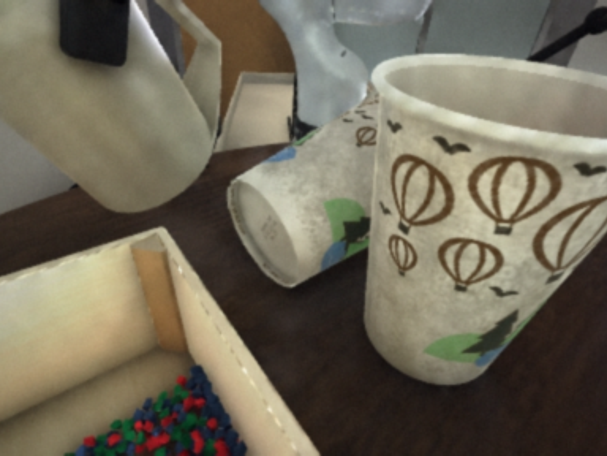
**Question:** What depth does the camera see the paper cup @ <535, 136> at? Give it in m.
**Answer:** Approx. 0.075m

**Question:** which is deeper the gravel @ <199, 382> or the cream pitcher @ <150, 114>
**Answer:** The cream pitcher

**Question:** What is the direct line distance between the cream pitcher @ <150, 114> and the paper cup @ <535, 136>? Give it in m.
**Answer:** Approx. 0.154m

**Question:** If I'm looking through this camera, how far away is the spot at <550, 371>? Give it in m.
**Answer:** Approx. 0.160m

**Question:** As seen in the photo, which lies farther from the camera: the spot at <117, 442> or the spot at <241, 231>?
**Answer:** The spot at <241, 231>

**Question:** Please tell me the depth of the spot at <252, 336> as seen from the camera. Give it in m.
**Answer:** Approx. 0.168m

